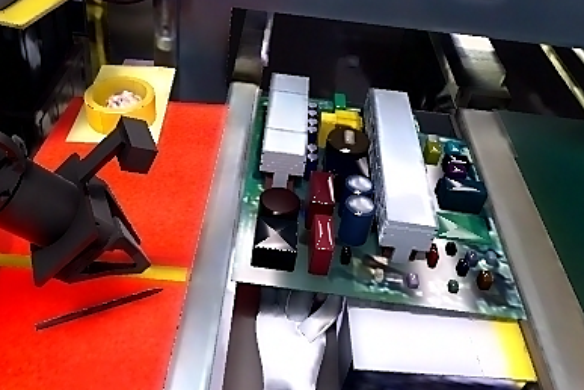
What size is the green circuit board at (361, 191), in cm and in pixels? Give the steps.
Real span ≈ 31.5 cm
Opposite edges: (246, 176), (488, 208)
Span in the image = √((488 - 246)² + (208 - 176)²) = 244 px
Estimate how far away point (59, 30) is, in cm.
201.8
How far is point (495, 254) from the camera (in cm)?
67.8
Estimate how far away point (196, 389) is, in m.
0.513
